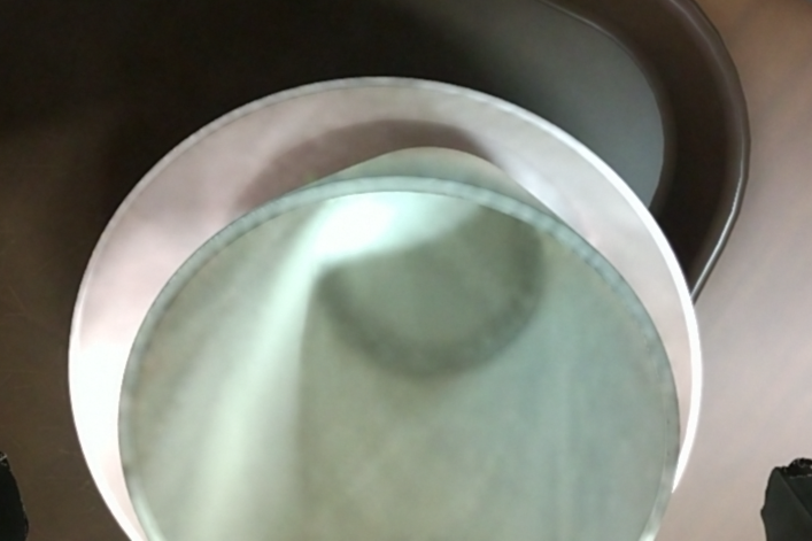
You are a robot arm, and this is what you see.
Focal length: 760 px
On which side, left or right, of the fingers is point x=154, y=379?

Left.

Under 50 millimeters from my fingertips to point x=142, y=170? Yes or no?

No.

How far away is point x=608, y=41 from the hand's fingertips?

About 11.8 centimeters.

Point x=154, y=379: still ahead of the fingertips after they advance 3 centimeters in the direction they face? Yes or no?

No.

